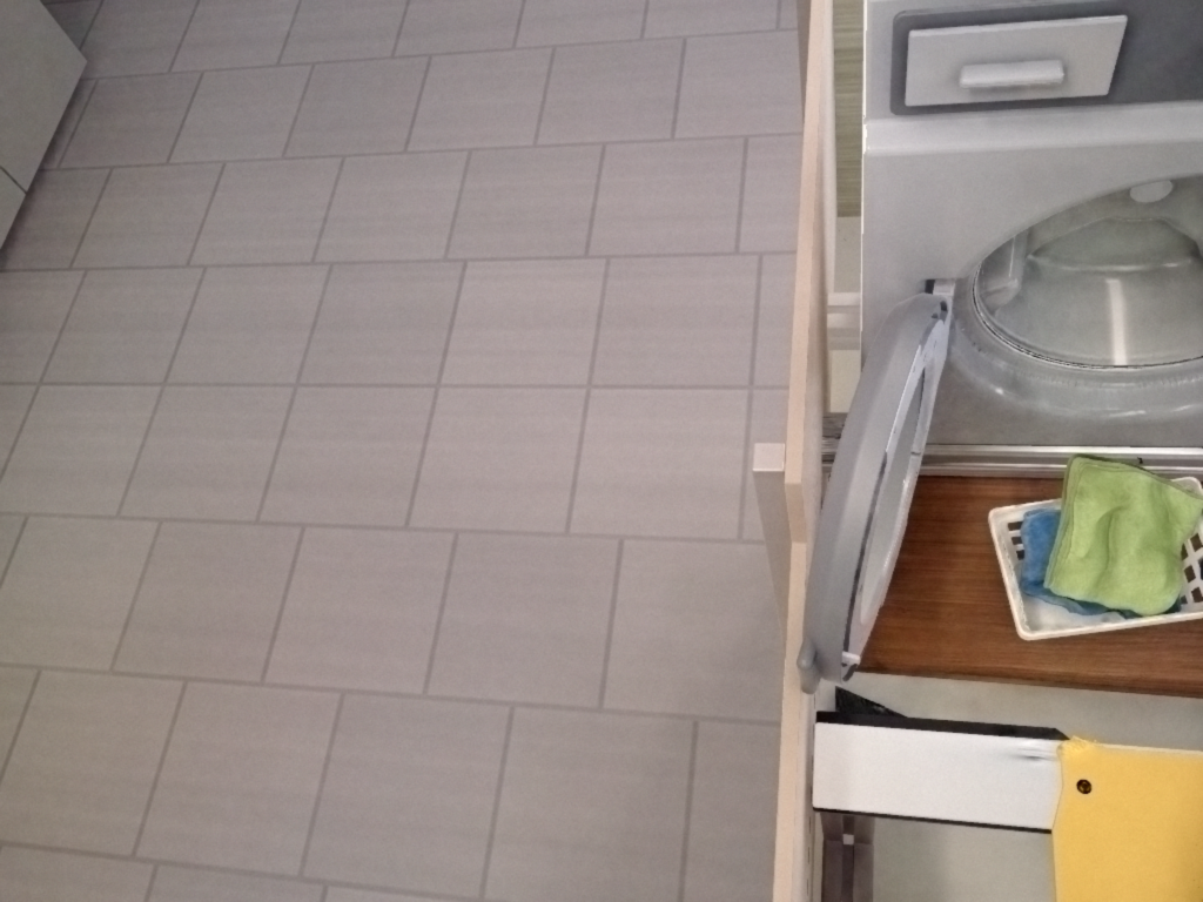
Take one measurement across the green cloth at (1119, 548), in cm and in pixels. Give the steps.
True span ≈ 10.4 cm
Endpoints: (1105, 607), (1139, 466)
Span in pixels = √((1139 - 1105)² + (607 - 466)²) = 145 px
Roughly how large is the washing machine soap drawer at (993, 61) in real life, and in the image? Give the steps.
True span ≈ 10.0 cm
Endpoints: (907, 67), (1118, 54)
Span in pixels = √((1118 - 907)² + (67 - 54)²) = 211 px
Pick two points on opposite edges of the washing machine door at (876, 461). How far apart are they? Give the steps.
True span ≈ 22.7 cm
Endpoints: (825, 680), (916, 295)
Span in pixels = √((916 - 825)² + (680 - 295)²) = 396 px
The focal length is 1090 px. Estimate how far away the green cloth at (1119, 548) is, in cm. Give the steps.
Distance from the camera = focal length × true span / span in pixels = 1090 × 10.4 / 145 = 78.2 cm
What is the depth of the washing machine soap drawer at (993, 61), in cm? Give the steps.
Distance from the camera = focal length × true span / span in pixels = 1090 × 10.0 / 211 = 51.7 cm
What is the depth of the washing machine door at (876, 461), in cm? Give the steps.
Distance from the camera = focal length × true span / span in pixels = 1090 × 22.7 / 396 = 62.5 cm
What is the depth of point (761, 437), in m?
1.94
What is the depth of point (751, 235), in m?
2.15
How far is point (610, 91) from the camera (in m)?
2.42
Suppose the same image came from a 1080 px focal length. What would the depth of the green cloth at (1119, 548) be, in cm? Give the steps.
Distance from the camera = focal length × true span / span in pixels = 1080 × 10.4 / 145 = 77.5 cm
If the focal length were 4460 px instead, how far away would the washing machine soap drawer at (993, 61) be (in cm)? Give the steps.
Distance from the camera = focal length × true span / span in pixels = 4460 × 10.0 / 211 = 211.4 cm
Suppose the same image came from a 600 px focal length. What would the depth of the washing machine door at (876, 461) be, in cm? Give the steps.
Distance from the camera = focal length × true span / span in pixels = 600 × 22.7 / 396 = 34.4 cm
